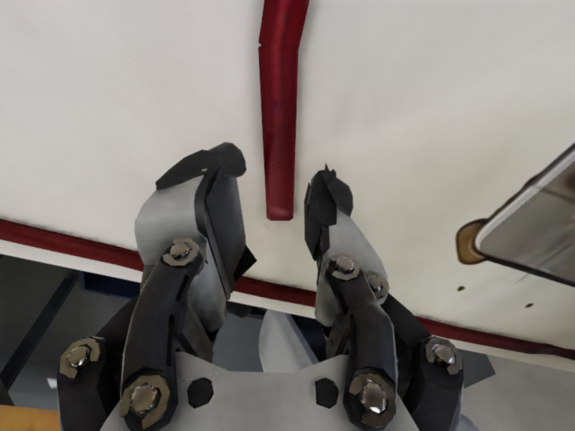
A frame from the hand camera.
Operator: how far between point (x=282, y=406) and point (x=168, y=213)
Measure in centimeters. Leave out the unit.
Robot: 5.4
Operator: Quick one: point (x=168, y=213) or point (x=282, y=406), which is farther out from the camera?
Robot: point (x=168, y=213)
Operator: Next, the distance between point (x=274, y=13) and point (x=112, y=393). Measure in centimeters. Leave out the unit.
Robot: 12.3
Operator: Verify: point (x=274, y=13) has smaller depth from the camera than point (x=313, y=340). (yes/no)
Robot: yes
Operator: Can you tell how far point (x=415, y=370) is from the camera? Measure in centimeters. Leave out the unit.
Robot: 7.5
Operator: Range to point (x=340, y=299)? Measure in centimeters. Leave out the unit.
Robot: 7.9
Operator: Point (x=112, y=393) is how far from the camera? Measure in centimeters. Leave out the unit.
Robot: 7.0
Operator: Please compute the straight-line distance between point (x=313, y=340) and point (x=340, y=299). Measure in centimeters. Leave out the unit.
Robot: 62.3
